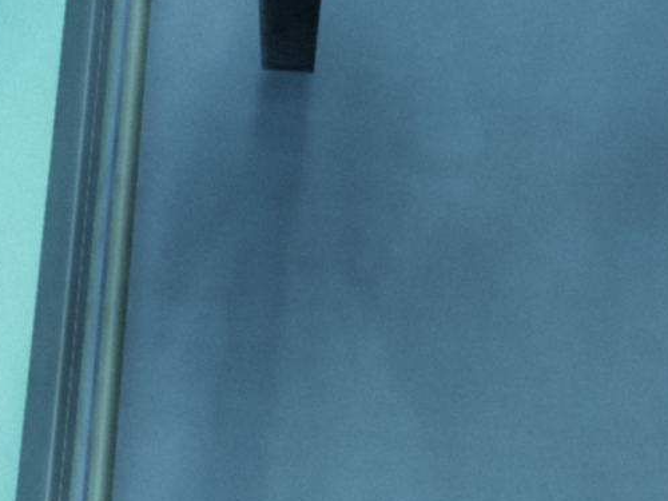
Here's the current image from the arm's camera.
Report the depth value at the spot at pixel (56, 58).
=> 21.6 centimeters
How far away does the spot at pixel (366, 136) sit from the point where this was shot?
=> 17.2 centimeters
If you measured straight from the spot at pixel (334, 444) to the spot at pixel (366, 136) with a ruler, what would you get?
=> 4.3 centimeters
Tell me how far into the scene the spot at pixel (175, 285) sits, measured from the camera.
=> 18.4 centimeters
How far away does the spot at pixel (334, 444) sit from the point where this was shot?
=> 16.2 centimeters
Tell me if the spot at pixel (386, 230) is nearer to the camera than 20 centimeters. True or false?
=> True
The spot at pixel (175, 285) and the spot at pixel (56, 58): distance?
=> 5.8 centimeters
